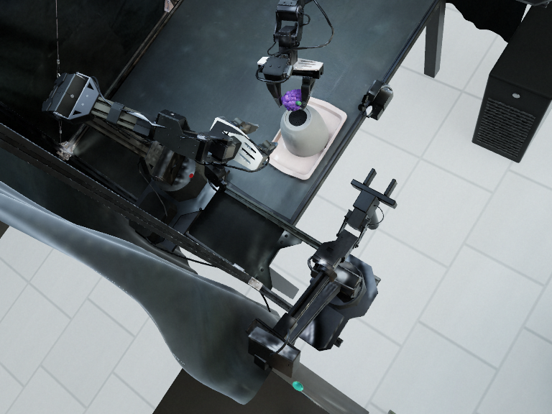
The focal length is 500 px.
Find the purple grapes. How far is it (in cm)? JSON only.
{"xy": [290, 100], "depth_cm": 119.7}
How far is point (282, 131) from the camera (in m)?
1.29
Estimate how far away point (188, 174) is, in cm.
130.7
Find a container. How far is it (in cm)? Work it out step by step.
Pixel: (304, 123)
Edge pixels: (282, 137), (326, 126)
Apparent size = sqrt((326 - 282)^2 + (137 - 126)^2) = 45 px
Real size: about 12.2 cm
Depth = focal length * real size / apparent size = 500 * 12.2 / 45 = 135.6 cm
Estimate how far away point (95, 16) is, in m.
1.44
